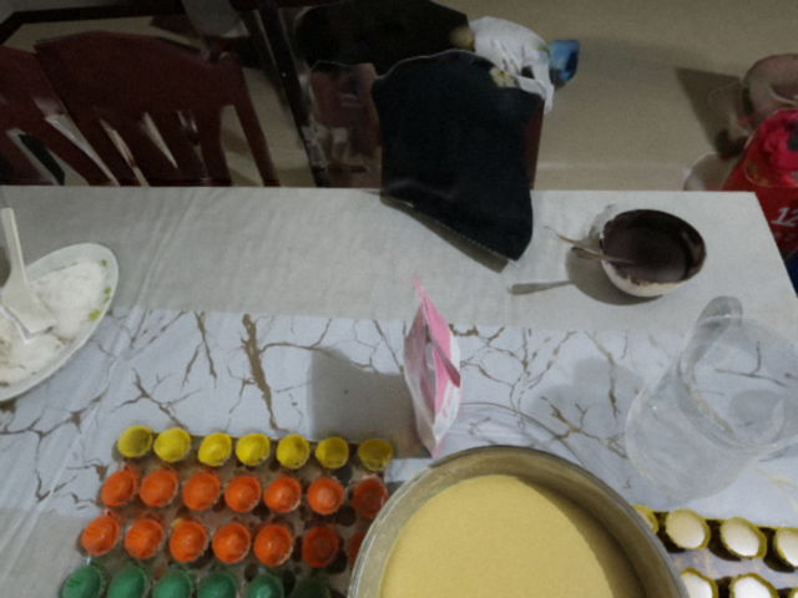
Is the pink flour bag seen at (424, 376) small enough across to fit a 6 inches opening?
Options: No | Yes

Yes

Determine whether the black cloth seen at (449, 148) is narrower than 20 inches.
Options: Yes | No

Yes

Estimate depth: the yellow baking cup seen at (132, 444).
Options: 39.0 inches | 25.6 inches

25.6 inches

